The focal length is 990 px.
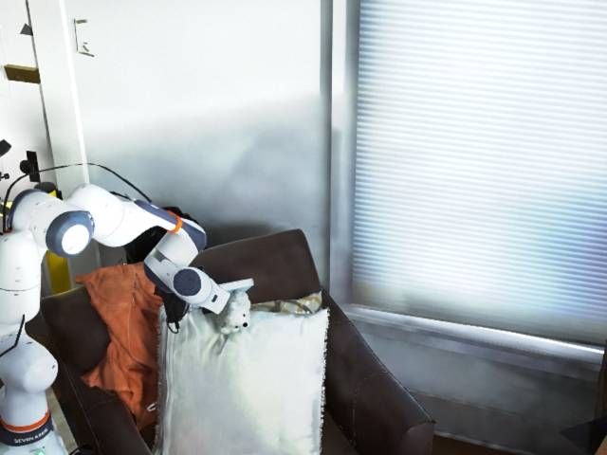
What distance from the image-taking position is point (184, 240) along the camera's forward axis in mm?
2489

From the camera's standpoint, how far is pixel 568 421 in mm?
3410

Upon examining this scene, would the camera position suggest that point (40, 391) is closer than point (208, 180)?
Yes

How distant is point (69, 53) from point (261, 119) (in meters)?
0.69

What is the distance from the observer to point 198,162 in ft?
11.03

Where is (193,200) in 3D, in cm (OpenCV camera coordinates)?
(-38.6, -9.4, 345.7)

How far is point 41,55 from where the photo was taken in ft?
10.89

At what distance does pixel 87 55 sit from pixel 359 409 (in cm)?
145.6

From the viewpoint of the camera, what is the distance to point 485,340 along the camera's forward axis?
10.629 feet

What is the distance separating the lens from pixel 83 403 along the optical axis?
2.81 meters

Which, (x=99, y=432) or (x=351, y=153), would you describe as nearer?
(x=99, y=432)

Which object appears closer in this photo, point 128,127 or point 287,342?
point 287,342

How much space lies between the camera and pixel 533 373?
132.07 inches

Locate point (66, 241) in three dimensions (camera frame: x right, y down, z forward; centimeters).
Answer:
(-51.0, 3.0, 213.6)

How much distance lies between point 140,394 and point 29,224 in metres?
0.86

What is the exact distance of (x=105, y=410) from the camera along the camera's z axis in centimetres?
276.1

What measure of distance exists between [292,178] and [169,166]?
453 millimetres

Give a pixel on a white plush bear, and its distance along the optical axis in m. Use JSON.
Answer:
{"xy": [232, 323], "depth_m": 2.703}
